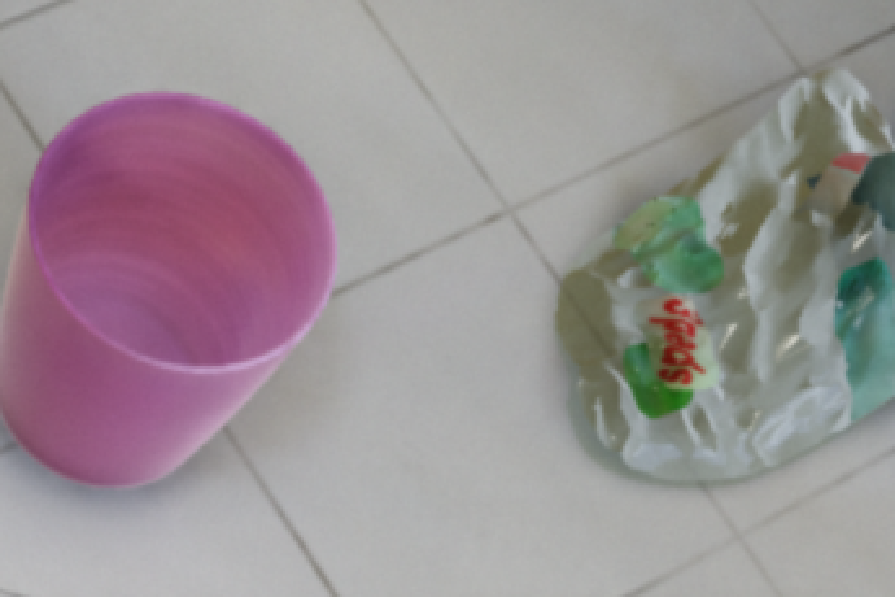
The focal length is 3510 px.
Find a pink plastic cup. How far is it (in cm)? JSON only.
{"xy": [136, 266], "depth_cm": 89.0}
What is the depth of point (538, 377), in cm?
92.6
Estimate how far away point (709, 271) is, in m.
0.940
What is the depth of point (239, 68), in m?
0.951
